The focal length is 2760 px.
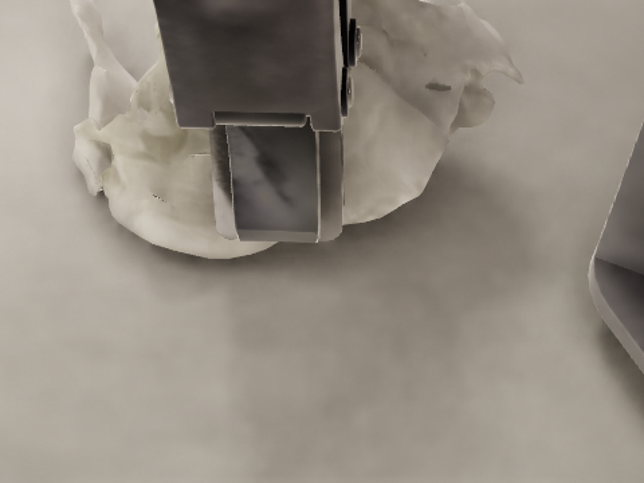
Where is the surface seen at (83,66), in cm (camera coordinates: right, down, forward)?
(-4.3, -3.2, 49.7)

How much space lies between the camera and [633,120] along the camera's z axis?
0.516 m

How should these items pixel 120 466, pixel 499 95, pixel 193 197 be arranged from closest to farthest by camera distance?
1. pixel 120 466
2. pixel 193 197
3. pixel 499 95

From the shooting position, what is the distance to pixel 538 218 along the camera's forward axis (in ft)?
1.614

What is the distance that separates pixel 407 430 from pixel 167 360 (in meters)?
0.041

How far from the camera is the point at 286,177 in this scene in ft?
1.452

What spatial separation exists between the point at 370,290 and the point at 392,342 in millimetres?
12

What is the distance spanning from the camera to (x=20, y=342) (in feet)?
1.465

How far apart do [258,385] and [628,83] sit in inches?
4.48

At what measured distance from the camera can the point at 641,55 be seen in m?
0.530

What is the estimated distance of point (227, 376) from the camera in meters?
0.450

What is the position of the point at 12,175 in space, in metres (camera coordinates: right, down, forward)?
(-0.053, -0.011, 0.473)

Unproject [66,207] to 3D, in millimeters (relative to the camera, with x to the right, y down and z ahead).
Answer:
(-44, -6, 471)

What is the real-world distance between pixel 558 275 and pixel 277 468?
0.072 meters

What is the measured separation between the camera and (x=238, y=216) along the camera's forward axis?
1.474ft

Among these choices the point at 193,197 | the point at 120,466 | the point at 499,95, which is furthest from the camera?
the point at 499,95

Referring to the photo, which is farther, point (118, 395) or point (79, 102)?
point (79, 102)

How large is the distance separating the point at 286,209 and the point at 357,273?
0.099ft

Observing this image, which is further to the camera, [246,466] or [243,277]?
[243,277]

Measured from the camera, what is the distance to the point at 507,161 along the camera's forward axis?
0.501 meters

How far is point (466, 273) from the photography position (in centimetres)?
47.8

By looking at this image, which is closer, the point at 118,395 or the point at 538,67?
the point at 118,395

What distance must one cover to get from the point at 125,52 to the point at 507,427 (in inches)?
4.09
